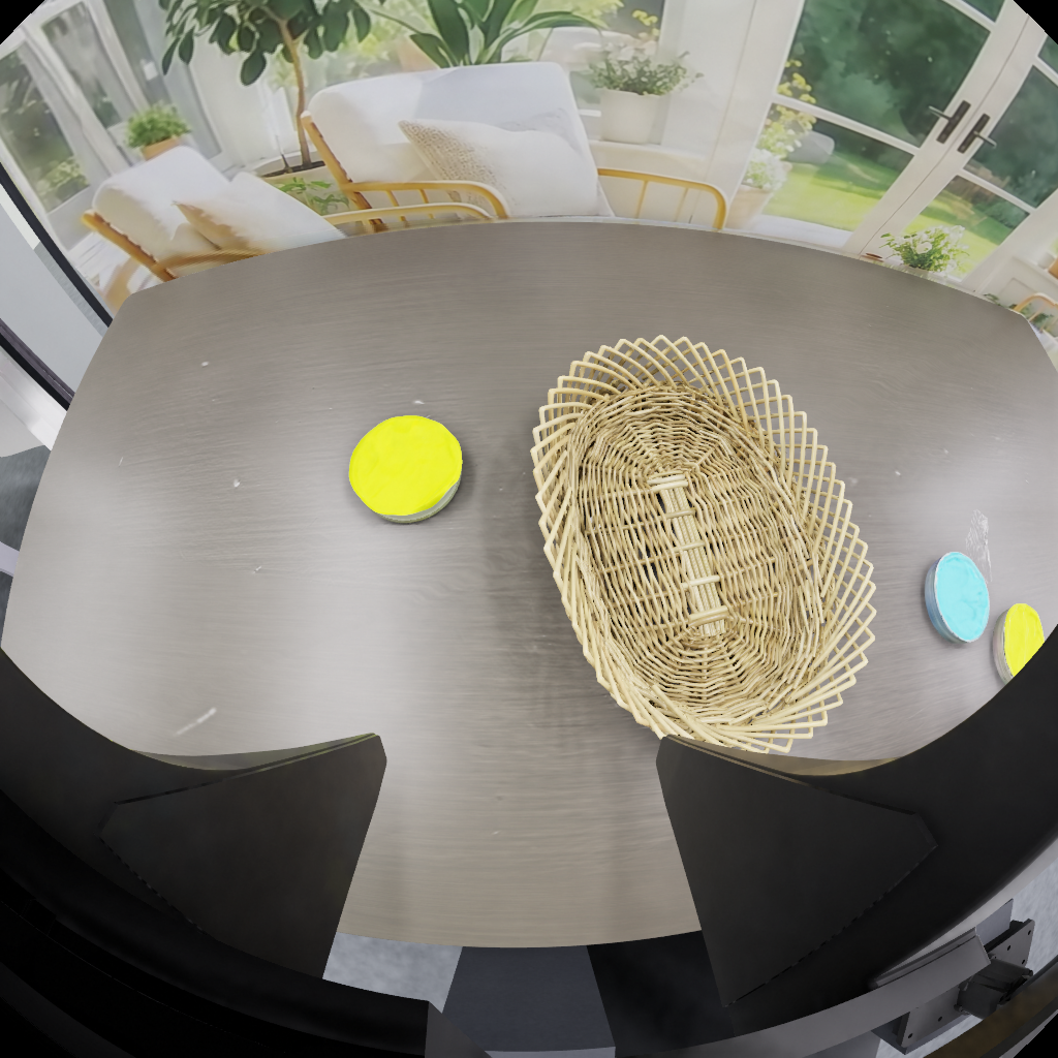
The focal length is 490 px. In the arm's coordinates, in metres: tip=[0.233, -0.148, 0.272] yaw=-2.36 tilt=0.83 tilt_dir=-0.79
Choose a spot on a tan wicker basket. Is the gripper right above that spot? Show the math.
Tan wicker basket: pixel (665, 709)
Going straight down, the gripper lands at: (524, 731)
Offset right in the image ≈ 0.091 m
Offset up in the image ≈ 0.012 m
Image right, in the arm's axes = (cos(yaw), sin(yaw)) = (cos(-2.36), sin(-2.36)) = (-0.710, -0.704)
Image up, in the arm's axes = (-sin(yaw), cos(yaw)) = (0.704, -0.710)
Move = offset right · image right + offset up · image up = 0.091 · (-0.710, -0.704) + 0.012 · (0.704, -0.710) = (-0.056, -0.073) m
Goal = tip + move = (0.233, -0.148) + (-0.056, -0.073) = (0.177, -0.221) m
Distance to move = √((-0.056)² + (-0.073)²) = 0.092 m
Lined up (within 0.02 m)? 0.092 ≥ 0.02, so no
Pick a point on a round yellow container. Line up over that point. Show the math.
Round yellow container: pixel (414, 470)
Going straight down, the gripper lands at: (524, 731)
Offset right in the image ≈ -0.087 m
Offset up in the image ≈ 0.192 m
Image right, in the arm's axes = (cos(yaw), sin(yaw)) = (cos(-2.36), sin(-2.36)) = (-0.710, -0.704)
Image up, in the arm's axes = (-sin(yaw), cos(yaw)) = (0.704, -0.710)
Move = offset right · image right + offset up · image up = -0.087 · (-0.710, -0.704) + 0.192 · (0.704, -0.710) = (0.197, -0.075) m
Goal = tip + move = (0.233, -0.148) + (0.197, -0.075) = (0.430, -0.223) m
Distance to move = √(0.197² + (-0.075)²) = 0.211 m
Lined up before moving (within 0.02 m)? 0.211 ≥ 0.02, so no
